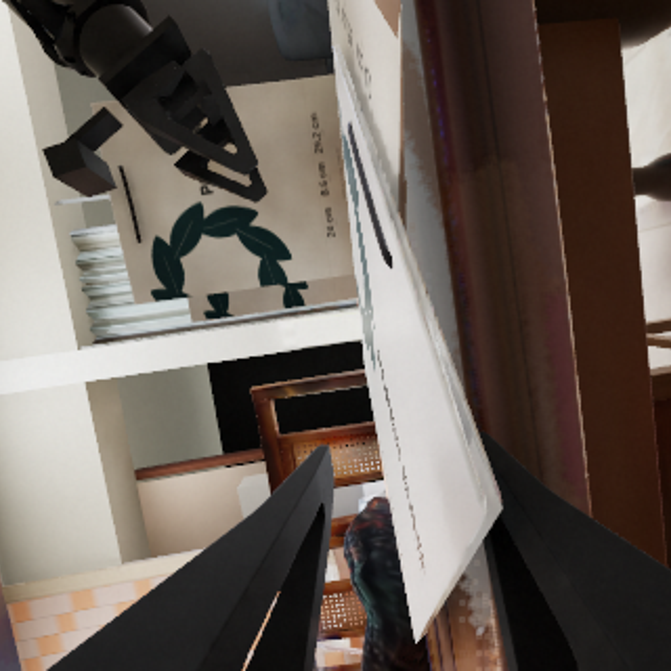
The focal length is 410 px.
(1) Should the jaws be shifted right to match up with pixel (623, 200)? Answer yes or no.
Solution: yes
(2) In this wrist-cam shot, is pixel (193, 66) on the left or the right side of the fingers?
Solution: left
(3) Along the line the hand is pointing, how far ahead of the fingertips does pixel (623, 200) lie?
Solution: 150 millimeters
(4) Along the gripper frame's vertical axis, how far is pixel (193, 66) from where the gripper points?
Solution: 114 millimeters up
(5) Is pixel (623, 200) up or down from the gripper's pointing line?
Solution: up
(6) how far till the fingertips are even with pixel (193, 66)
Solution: 246 millimeters
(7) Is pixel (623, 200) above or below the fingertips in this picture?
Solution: above
